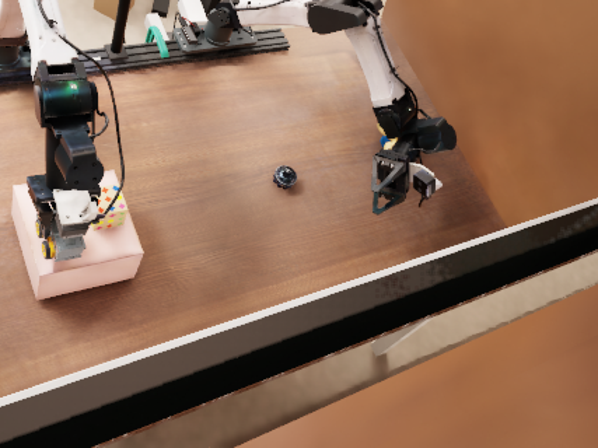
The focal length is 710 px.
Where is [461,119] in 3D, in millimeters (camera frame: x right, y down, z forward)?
(405, -260, 1774)

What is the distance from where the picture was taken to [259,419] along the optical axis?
2069mm

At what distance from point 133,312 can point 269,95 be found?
2.149 ft

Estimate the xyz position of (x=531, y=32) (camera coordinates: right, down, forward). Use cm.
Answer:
(46.6, -38.4, 143.1)

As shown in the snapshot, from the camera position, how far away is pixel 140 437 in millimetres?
1921

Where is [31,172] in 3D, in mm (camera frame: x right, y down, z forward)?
(-521, -100, 1367)

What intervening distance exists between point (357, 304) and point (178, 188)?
1.947 ft

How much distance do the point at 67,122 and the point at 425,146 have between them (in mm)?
740

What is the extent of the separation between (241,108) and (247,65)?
0.139 m

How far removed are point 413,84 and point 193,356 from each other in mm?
1225

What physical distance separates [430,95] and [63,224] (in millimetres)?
1145

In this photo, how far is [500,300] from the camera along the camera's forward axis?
2.627m

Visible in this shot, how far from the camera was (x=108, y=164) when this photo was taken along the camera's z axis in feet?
4.721

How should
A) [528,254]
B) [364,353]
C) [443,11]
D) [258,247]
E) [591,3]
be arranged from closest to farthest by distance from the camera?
[528,254] → [591,3] → [258,247] → [443,11] → [364,353]

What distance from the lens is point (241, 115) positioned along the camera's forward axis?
1631 mm

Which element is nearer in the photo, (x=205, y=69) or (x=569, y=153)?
(x=569, y=153)

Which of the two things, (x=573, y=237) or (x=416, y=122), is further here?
(x=416, y=122)

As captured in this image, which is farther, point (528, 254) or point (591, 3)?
point (591, 3)

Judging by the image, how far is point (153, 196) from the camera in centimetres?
144.0

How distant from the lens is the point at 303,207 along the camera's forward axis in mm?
1565

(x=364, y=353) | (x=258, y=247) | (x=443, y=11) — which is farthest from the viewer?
(x=364, y=353)

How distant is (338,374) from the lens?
2.234 meters

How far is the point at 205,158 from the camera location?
1534mm
